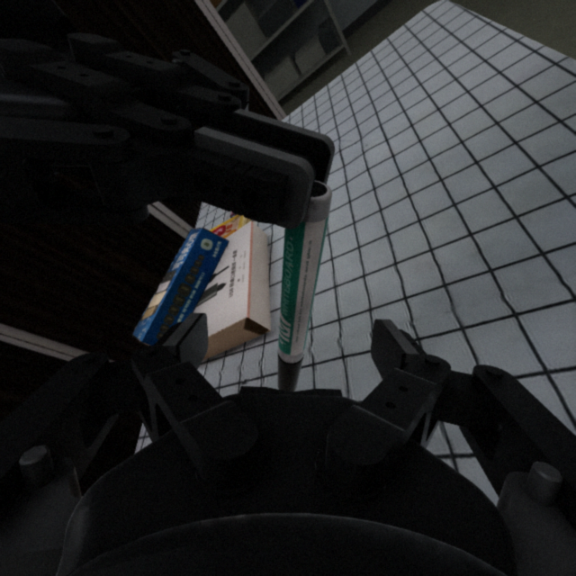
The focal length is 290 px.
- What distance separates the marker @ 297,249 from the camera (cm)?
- Close to 11 centimetres.
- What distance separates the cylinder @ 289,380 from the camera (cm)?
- Close to 18 centimetres.
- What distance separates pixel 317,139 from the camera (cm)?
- Close to 9 centimetres.
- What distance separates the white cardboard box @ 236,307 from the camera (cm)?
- Close to 39 centimetres.
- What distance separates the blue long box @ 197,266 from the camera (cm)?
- Close to 47 centimetres.
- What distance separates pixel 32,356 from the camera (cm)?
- Close to 72 centimetres.
